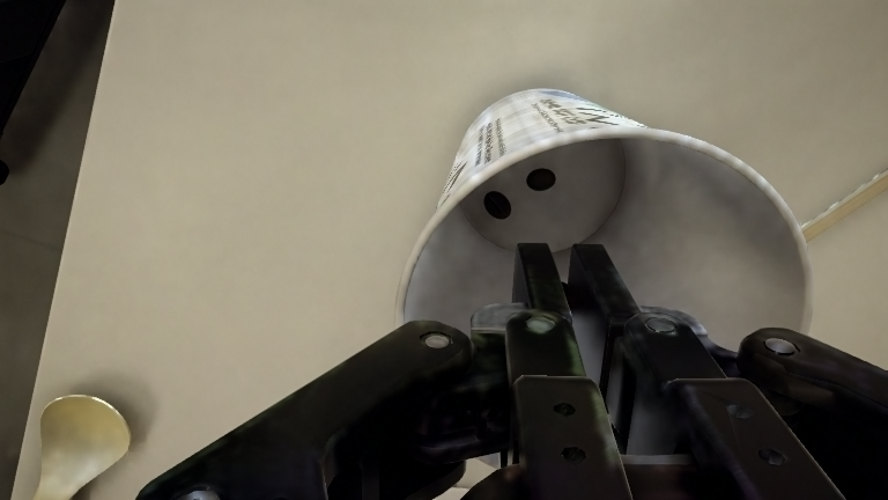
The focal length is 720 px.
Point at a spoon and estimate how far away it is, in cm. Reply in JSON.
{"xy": [88, 438], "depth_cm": 29.9}
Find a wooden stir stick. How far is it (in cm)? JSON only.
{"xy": [852, 203], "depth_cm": 26.2}
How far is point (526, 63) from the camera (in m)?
0.24
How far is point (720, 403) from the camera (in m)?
0.10
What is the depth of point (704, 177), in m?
0.18
